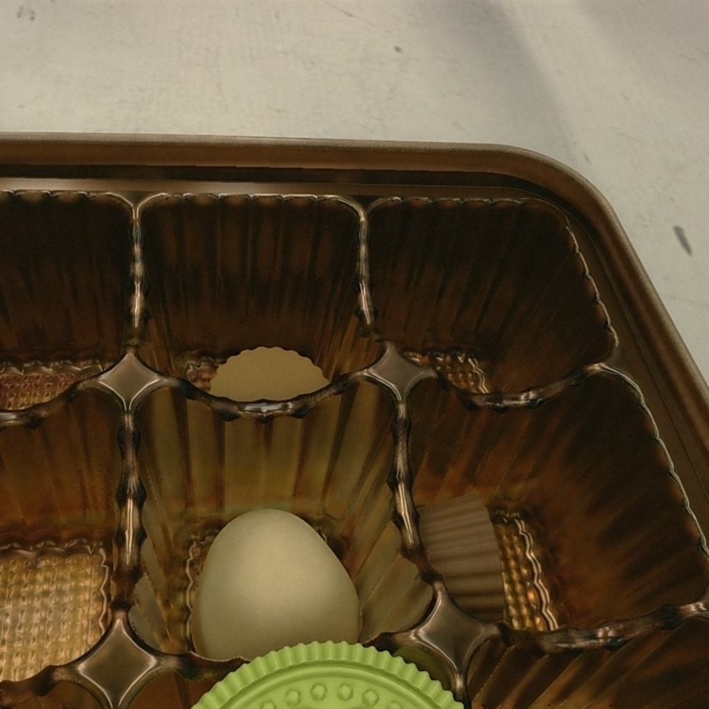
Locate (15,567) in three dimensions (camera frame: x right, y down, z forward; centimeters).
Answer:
(-6.4, 4.0, 14.5)

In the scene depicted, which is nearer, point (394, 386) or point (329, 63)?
point (394, 386)

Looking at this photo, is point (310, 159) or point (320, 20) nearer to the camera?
point (310, 159)

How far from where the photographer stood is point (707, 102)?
29.6 centimetres

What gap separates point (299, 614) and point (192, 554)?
36 mm

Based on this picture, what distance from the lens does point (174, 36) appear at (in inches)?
10.63

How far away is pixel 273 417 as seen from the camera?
0.131 m

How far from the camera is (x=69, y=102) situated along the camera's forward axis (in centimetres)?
24.0

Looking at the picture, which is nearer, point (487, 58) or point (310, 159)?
point (310, 159)

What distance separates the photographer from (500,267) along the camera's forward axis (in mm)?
172

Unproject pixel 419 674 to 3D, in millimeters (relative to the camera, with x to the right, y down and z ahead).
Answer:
(8, 41, 99)

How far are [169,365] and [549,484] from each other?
86 millimetres

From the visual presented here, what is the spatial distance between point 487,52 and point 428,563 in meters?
0.236

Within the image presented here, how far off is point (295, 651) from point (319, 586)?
2.8 centimetres

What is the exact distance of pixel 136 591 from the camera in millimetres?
107

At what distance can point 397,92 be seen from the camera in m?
0.269

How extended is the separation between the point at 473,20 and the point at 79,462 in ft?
0.825

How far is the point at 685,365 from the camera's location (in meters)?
0.126

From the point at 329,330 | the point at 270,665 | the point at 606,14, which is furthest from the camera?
the point at 606,14

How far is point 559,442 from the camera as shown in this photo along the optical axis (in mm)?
149

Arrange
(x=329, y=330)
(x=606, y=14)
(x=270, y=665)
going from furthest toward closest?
(x=606, y=14) → (x=329, y=330) → (x=270, y=665)

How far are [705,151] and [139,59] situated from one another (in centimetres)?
20.1

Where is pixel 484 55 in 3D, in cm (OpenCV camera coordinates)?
(4.9, -11.4, 29.2)
